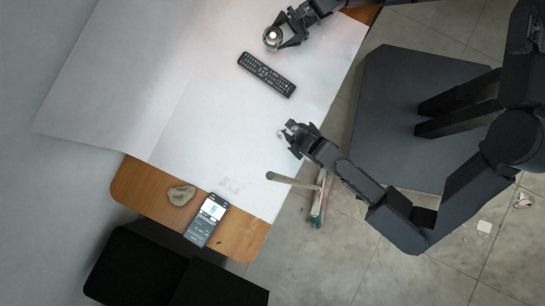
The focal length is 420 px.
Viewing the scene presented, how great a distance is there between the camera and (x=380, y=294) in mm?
2005

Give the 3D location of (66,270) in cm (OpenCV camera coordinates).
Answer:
(-63.5, 36.4, 129.0)

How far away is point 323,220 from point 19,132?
4.940 ft

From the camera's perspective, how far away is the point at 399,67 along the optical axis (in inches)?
71.78

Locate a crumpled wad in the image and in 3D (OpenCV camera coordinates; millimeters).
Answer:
(524, 201), at (1232, 235, 2043)

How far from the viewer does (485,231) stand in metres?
2.043

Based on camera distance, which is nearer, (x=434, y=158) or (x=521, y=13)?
(x=521, y=13)

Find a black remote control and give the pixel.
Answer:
(279, 86)

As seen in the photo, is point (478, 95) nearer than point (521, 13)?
No

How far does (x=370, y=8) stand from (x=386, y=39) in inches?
31.41

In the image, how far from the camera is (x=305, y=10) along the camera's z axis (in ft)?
3.837

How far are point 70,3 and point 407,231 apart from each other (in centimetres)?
89.4

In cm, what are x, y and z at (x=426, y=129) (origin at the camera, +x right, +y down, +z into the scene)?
(61.7, -9.5, 167.9)

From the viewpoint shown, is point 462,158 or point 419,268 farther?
point 419,268

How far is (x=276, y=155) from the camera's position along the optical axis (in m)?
1.296

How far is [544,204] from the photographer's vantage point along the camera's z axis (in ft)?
6.783

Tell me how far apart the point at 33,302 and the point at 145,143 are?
1.743ft

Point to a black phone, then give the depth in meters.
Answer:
(195, 236), 1.260 meters

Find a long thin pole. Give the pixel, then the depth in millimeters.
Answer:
[324, 187], 1981 millimeters

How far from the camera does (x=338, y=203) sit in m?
2.025

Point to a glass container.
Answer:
[272, 48]

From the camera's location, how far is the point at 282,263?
1.995 metres
